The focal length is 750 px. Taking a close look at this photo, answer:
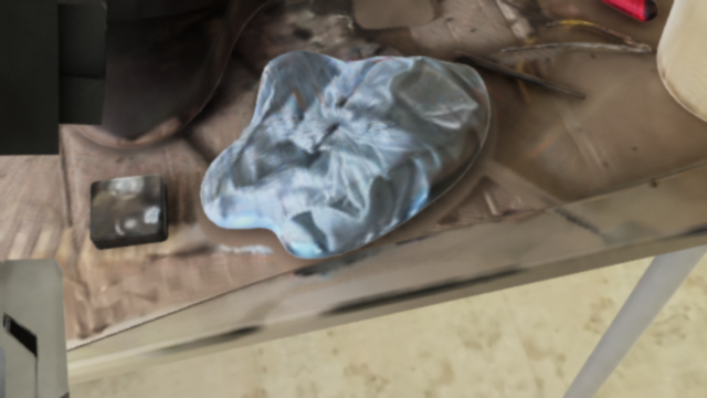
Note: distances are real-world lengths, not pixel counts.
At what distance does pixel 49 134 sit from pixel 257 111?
26.8 centimetres

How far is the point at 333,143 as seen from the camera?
49.2 centimetres

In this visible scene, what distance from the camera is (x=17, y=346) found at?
0.431 ft

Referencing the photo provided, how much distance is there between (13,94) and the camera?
24.3cm

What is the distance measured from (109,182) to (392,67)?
8.07 inches

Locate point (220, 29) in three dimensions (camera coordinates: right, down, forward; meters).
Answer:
(-0.096, -0.123, 0.545)

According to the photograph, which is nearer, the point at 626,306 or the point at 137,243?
the point at 137,243

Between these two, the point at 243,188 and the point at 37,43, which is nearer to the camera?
the point at 37,43

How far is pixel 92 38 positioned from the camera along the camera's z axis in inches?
10.38

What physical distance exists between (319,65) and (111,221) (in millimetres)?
173

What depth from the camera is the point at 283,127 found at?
0.49m

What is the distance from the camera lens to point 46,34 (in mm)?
236

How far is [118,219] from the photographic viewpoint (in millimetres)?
490

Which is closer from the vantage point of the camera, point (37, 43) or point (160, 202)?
point (37, 43)

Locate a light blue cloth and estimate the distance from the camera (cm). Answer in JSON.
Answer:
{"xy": [355, 122], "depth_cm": 50.4}

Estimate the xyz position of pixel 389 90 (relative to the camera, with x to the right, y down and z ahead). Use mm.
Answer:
(24, -73, 504)

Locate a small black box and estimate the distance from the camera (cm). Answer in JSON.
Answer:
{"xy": [143, 221], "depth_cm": 48.9}

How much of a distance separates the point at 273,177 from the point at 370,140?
0.07 m

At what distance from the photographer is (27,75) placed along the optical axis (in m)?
0.24

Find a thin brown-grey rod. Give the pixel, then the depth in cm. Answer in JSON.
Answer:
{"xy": [504, 71], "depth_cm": 55.7}
